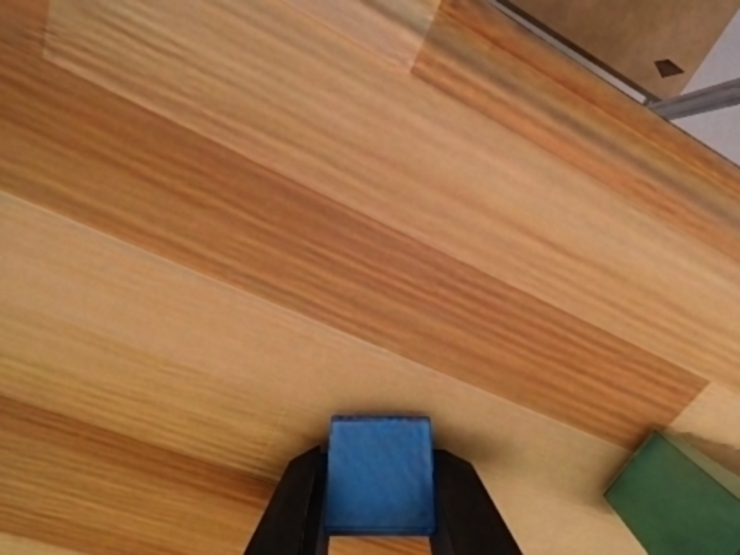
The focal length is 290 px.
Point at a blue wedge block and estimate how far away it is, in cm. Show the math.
Position in the image: (362, 489)
Opposite edges: (326, 475), (433, 476)
Apparent size = sqrt((433 - 326)^2 + (476 - 475)^2) = 107 px
Physical size: about 2.9 cm
Depth = focal length * physical size / apparent size = 290 * 2.9 / 107 = 7.9 cm
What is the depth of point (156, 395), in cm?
8.3
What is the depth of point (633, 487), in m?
0.088
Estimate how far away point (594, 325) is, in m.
0.078
